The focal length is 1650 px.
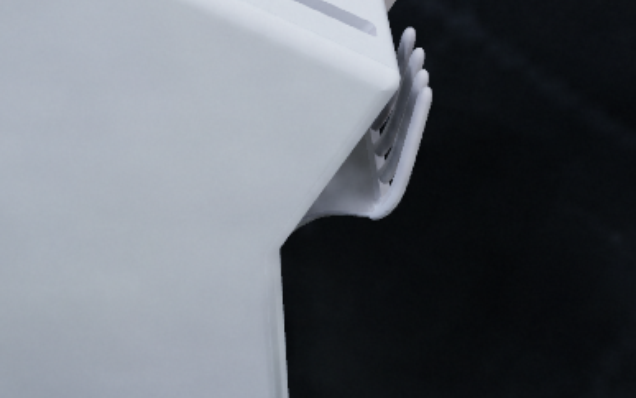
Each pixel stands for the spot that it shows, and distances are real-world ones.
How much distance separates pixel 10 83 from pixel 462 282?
14.4cm

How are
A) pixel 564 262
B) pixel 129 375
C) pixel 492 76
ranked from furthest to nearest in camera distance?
1. pixel 492 76
2. pixel 564 262
3. pixel 129 375

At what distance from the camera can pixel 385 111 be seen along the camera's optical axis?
27.8 cm

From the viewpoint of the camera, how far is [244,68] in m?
0.248

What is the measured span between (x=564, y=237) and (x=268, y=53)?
142mm

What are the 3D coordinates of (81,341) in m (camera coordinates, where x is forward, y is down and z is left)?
(0.282, 0.024, 0.041)

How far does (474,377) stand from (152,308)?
0.291 ft

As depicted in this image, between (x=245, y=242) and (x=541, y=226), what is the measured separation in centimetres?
12.0

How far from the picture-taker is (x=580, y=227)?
0.373 metres

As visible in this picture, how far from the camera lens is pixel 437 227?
37.5cm

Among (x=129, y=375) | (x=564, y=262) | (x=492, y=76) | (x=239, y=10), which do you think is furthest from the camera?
(x=492, y=76)

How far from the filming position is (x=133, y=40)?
0.797 feet

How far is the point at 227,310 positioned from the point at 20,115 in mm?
53

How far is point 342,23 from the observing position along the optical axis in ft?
0.835

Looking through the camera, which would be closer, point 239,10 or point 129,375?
point 239,10

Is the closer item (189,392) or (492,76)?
(189,392)

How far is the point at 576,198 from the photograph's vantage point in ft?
1.246

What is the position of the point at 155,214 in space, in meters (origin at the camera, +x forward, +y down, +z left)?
(0.265, 0.003, 0.026)

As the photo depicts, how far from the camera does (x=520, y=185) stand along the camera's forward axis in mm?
384

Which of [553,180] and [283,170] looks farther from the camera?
[553,180]

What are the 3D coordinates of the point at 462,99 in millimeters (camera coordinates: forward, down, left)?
(409, -25, -36)

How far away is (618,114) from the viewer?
40.1 cm

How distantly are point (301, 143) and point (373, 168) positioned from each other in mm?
22
